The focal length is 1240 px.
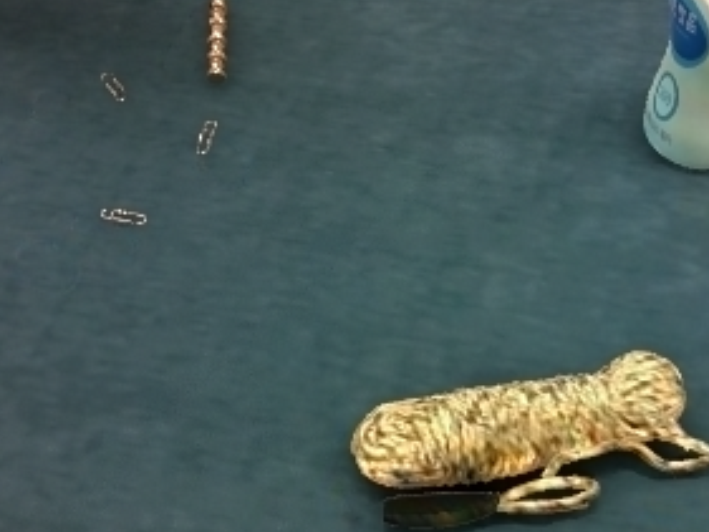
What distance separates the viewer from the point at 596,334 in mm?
674

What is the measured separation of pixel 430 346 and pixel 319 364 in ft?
0.201

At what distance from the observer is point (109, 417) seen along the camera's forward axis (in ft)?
2.196

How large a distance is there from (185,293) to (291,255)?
0.064 meters

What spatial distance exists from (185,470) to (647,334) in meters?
0.258

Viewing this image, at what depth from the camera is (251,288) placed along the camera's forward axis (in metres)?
0.714

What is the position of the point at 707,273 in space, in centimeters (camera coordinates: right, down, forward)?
(20.0, 0.4, 69.2)

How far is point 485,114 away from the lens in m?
0.783

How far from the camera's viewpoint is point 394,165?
2.503 feet

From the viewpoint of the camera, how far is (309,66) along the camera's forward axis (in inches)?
32.35

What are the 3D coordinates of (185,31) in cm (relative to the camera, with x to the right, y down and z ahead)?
(-11.1, -15.5, 85.2)

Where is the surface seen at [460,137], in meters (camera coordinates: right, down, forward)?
(0.066, -0.079, 0.772)

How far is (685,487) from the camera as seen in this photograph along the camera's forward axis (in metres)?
0.612

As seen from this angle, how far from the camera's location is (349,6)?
0.855m

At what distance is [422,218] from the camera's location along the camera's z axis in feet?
2.412
